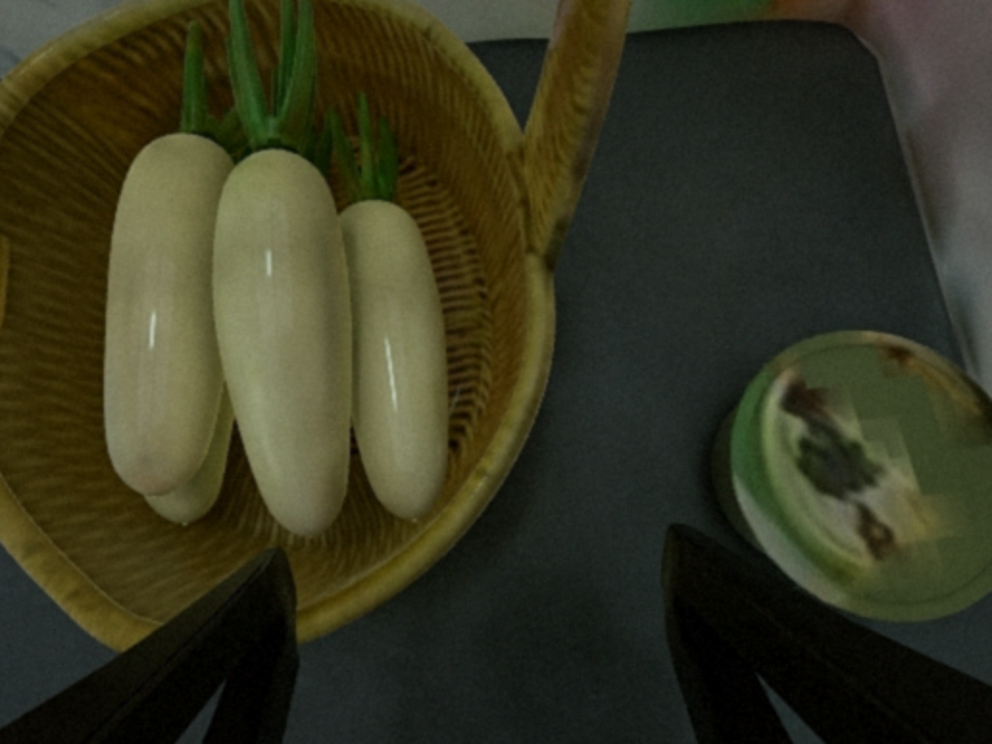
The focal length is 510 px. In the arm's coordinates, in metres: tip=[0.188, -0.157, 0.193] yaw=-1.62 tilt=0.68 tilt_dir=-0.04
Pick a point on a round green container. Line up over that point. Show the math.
Round green container: pixel (864, 468)
Where the gripper would land: (477, 526)
Error right in the image ~ 0.155 m
Error up in the image ~ 0.016 m
Image right, in the arm's axes = (cos(yaw), sin(yaw)) = (cos(-1.62), sin(-1.62)) = (-0.049, -0.999)
Image up, in the arm's axes = (-sin(yaw), cos(yaw)) = (0.999, -0.049)
Move = error right * image right + error up * image up = 0.155 * (-0.049, -0.999) + 0.016 * (0.999, -0.049) = (0.008, -0.156) m
Target = tip + move = (0.188, -0.157) + (0.008, -0.156) = (0.196, -0.313) m
Distance to move = sqrt(0.008**2 + (-0.156)**2) = 0.156 m
Lined up already (within 0.02 m)? 0.156 >= 0.02, so no
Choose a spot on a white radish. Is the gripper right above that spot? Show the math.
White radish: pixel (400, 368)
Where the gripper would land: (477, 526)
Error right in the image ~ -0.026 m
Error up in the image ~ 0.066 m
Image right, in the arm's axes = (cos(yaw), sin(yaw)) = (cos(-1.62), sin(-1.62)) = (-0.049, -0.999)
Image up, in the arm's axes = (-sin(yaw), cos(yaw)) = (0.999, -0.049)
Move = error right * image right + error up * image up = -0.026 * (-0.049, -0.999) + 0.066 * (0.999, -0.049) = (0.067, 0.023) m
Target = tip + move = (0.188, -0.157) + (0.067, 0.023) = (0.255, -0.134) m
Distance to move = sqrt(0.067**2 + 0.023**2) = 0.071 m
Lined up (within 0.02 m)? 0.071 >= 0.02, so no
